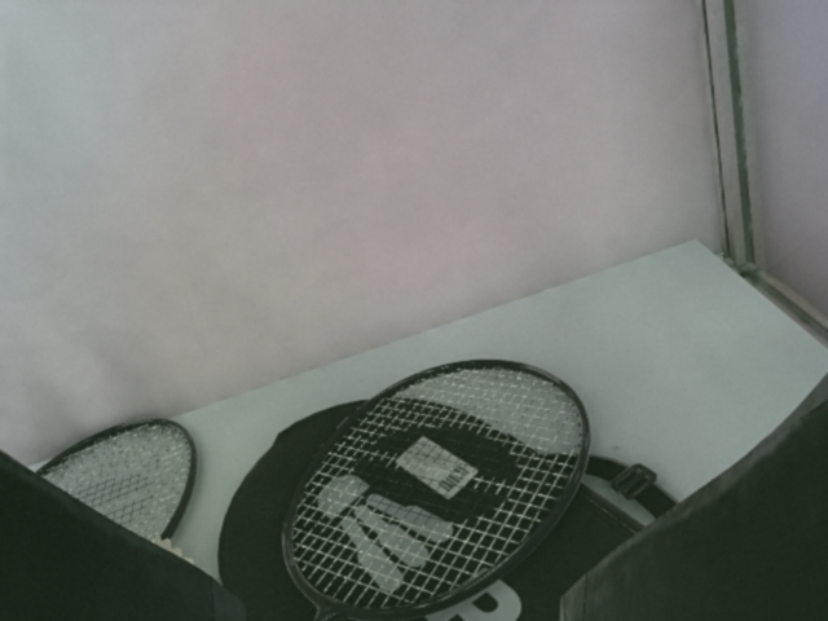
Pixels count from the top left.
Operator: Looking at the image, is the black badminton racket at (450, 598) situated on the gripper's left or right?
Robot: Looks like right.
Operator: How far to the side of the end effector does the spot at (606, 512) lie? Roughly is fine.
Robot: 5 in right to line up with the spot at (606, 512).
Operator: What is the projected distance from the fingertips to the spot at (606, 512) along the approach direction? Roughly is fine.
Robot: Around 13 in to go.
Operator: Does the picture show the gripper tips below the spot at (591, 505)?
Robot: Yes.
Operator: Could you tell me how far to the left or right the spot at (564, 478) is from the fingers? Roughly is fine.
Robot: Roughly 4 in right.
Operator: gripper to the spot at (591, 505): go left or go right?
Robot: Right.
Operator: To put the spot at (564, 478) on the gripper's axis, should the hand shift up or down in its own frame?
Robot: In gripper coordinates, pointing straight at the spot at (564, 478) requires the gripper to move down.
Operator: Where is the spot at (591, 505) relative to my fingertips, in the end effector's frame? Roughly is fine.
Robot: Using the gripper's own axes, the move from the fingertips to the spot at (591, 505) is 5 in right, 6 in down and 13 in forward.
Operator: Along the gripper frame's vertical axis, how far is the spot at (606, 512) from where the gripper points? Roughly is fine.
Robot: The up/down move of the end effector in its own frame that lines it up with the spot at (606, 512) is 6 in down.
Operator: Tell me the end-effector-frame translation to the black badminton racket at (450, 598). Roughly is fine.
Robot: In the end effector's own frame, reaching the black badminton racket at (450, 598) takes a move of 1 in right, 7 in down and 11 in forward.
